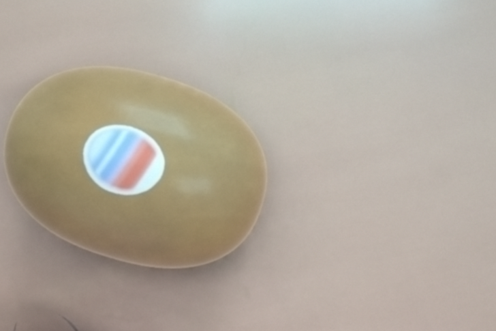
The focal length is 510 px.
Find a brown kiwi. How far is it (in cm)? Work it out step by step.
Position in the image: (193, 156)
Edge pixels: (6, 130), (262, 203)
Size in the image = sqrt((262 - 6)^2 + (203 - 130)^2) = 266 px
Physical size ≈ 7.2 cm
Depth = focal length * physical size / size in the image = 510 * 7.2 / 266 = 13.8 cm
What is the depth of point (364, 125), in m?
0.190
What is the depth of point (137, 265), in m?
0.178
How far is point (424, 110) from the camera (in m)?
0.192
